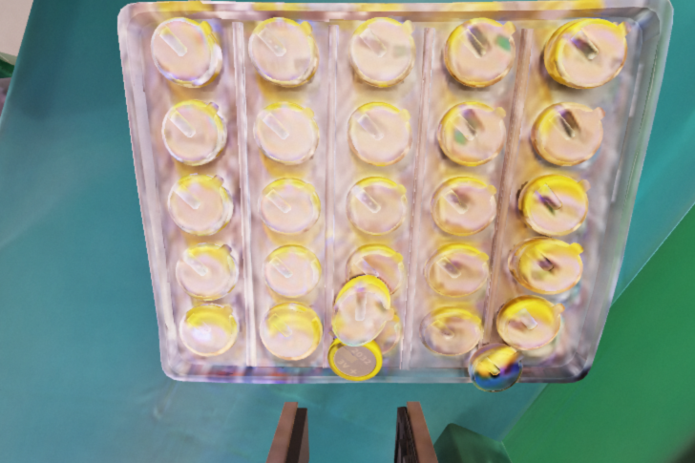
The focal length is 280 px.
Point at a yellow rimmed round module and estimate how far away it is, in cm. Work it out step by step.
Position in the image: (341, 362)
Edges: (328, 352), (381, 364)
Apparent size = √((381 − 328)² + (364 − 352)²) = 54 px
Physical size ≈ 2.1 cm
Depth = focal length × physical size ÷ apparent size = 280 × 2.1 ÷ 54 = 10.9 cm
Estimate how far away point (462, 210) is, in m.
0.099
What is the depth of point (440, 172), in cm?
10.0
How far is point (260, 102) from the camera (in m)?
0.097
